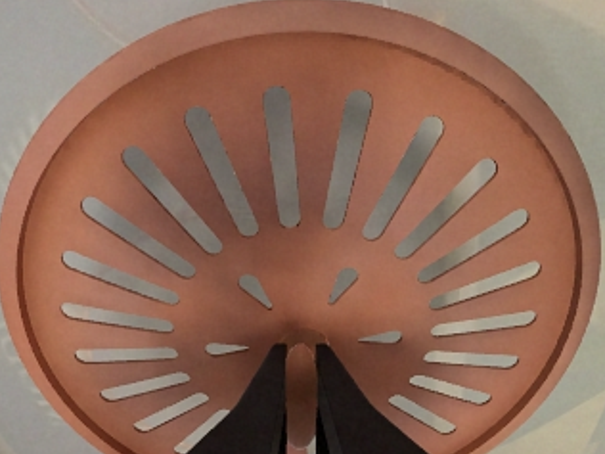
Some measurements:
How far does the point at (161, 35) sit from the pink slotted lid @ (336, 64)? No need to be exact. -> 3 centimeters
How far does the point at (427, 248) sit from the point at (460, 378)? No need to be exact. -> 5 centimeters
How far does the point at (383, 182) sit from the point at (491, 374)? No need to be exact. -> 7 centimeters
